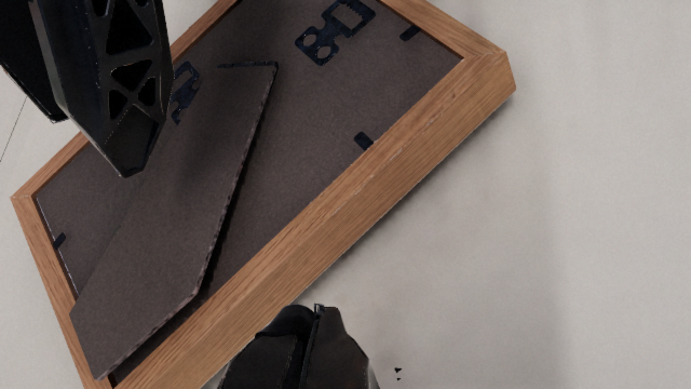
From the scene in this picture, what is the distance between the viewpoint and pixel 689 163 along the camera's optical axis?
0.17 m

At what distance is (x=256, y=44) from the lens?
22.7 centimetres

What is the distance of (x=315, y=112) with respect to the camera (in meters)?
0.20

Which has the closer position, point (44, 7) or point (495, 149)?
point (44, 7)

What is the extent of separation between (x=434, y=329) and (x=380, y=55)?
0.303 ft

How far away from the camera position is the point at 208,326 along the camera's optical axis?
17.9 centimetres

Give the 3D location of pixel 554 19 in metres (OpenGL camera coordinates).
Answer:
(0.075, 0.063, -0.210)

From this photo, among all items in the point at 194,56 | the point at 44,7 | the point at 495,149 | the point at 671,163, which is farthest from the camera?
the point at 194,56

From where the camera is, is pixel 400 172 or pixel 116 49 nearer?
pixel 116 49

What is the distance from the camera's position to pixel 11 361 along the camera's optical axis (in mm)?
247

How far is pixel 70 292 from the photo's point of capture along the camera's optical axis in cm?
20.9

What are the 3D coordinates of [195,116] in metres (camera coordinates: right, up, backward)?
(-0.055, 0.029, -0.216)

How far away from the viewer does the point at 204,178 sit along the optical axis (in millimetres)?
199

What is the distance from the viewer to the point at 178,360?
17.9 cm

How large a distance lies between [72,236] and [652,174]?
20.3 centimetres

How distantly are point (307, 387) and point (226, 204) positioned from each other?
130 millimetres

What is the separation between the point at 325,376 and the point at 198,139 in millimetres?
155
